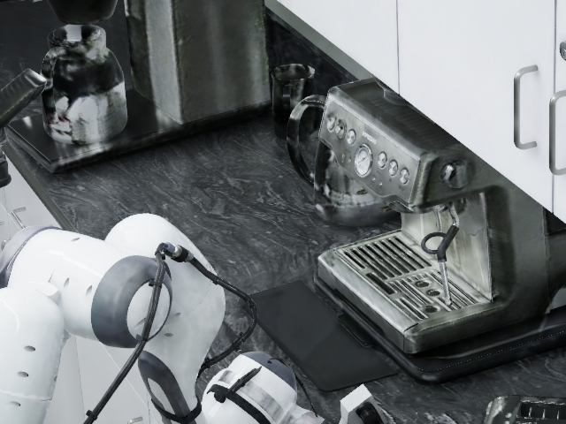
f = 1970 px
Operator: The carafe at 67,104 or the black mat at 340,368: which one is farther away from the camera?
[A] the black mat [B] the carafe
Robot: [B]
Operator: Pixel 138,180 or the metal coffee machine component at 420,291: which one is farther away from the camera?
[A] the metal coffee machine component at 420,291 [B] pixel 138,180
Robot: [B]
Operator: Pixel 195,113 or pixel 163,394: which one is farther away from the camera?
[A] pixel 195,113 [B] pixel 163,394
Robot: [A]
